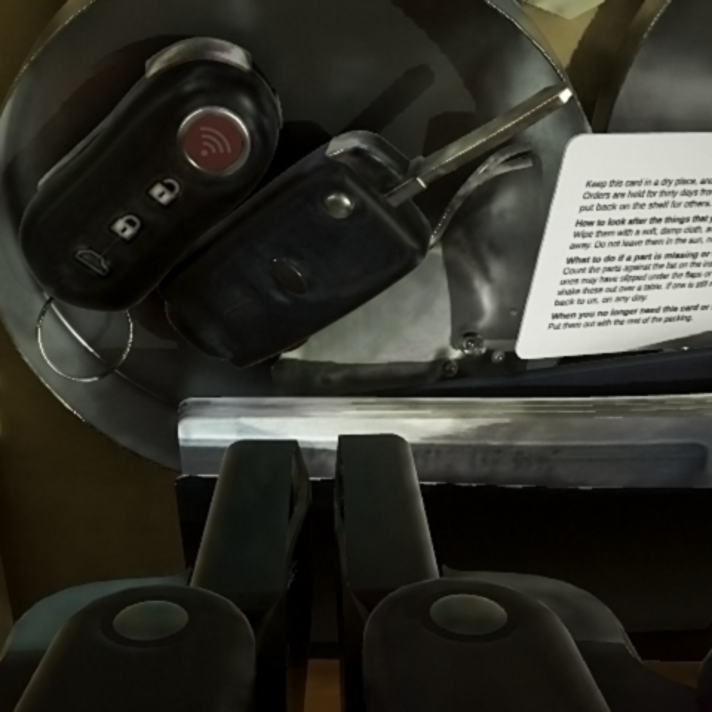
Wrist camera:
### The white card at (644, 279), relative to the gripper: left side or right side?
Right.

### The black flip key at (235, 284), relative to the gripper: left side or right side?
Left.

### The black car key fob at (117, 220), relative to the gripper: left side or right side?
Left.

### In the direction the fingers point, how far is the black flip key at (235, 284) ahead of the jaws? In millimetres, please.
148 millimetres.

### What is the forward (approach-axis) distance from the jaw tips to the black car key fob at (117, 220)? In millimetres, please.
140 millimetres.

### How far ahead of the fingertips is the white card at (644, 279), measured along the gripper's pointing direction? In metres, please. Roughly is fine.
0.14 metres.

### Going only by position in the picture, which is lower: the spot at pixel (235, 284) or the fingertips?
The fingertips.

